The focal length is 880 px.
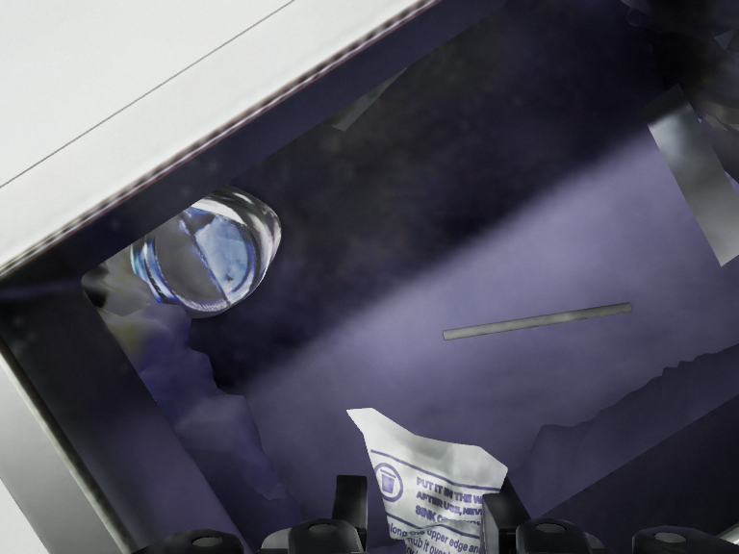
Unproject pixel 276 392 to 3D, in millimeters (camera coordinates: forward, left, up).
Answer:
(587, 62, -77)

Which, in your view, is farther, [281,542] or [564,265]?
[564,265]

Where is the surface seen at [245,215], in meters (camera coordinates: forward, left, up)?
(0.561, 0.079, 0.039)

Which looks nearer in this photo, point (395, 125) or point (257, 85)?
point (257, 85)

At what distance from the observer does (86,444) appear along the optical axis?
22.8 centimetres

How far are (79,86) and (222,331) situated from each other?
1.241 ft

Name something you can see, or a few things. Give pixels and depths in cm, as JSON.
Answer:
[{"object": "crumpled packet", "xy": [422, 491], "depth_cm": 18.3}]

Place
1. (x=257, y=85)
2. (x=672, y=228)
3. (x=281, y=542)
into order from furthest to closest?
(x=672, y=228), (x=257, y=85), (x=281, y=542)

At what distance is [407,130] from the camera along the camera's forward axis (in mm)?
578

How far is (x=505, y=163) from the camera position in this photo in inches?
22.69

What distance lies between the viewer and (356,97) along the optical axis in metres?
0.285

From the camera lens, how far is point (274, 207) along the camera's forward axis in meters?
0.581

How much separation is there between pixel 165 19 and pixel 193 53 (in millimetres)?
10

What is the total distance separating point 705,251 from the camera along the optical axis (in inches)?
22.47

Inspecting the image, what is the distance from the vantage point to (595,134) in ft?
1.872

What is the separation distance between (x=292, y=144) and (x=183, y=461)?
0.327 metres

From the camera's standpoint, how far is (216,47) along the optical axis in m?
0.213

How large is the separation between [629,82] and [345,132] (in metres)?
0.190
